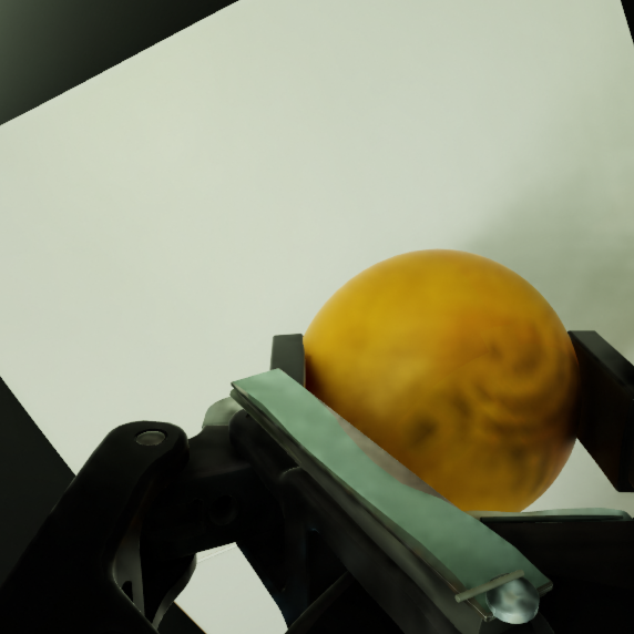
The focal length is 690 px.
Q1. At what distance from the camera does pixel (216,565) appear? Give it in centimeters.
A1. 28.1

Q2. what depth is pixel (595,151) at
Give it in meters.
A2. 0.227

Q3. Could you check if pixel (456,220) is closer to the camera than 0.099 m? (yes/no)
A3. no

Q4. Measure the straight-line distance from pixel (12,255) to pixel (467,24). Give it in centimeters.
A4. 16.3

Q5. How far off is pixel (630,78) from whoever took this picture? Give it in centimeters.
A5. 22.0

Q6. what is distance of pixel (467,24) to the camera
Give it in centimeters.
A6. 21.1

